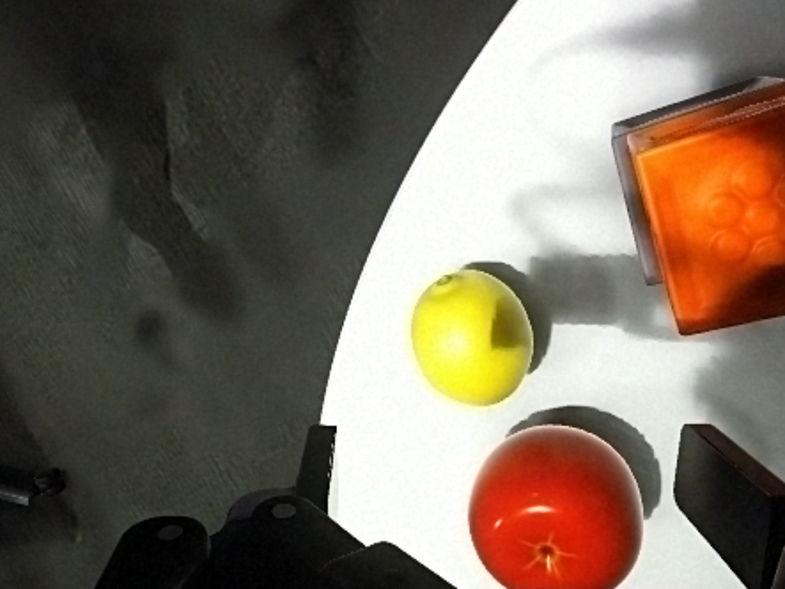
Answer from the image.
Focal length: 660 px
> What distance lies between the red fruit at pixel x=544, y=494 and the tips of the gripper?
4.3 inches
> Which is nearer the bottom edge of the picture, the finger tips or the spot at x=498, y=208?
the finger tips
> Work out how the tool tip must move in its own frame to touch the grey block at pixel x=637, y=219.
2.4 inches right, 2.0 inches up, 2.9 inches forward
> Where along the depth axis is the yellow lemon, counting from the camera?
10.6 inches
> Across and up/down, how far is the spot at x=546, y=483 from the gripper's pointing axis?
1.5 inches right, 2.3 inches down
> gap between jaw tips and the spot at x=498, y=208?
6.1 inches
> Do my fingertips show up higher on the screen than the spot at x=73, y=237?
no
